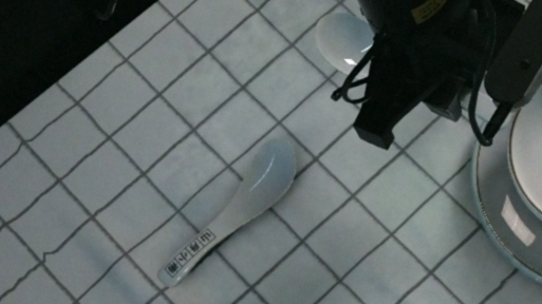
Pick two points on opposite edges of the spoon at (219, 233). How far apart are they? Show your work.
Physical size ≈ 12.2 cm
Edges: (177, 285), (291, 146)
Apparent size = sqrt((291 - 177)^2 + (285 - 146)^2) = 180 px
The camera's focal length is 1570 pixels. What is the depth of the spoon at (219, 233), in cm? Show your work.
Distance = focal length * physical size / apparent size = 1570 * 12.2 / 180 = 106.4 cm
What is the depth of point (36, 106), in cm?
113.0
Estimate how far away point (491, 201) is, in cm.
105.0
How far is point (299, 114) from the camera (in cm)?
110.4
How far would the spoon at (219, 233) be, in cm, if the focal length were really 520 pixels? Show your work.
Distance = focal length * physical size / apparent size = 520 * 12.2 / 180 = 35.2 cm
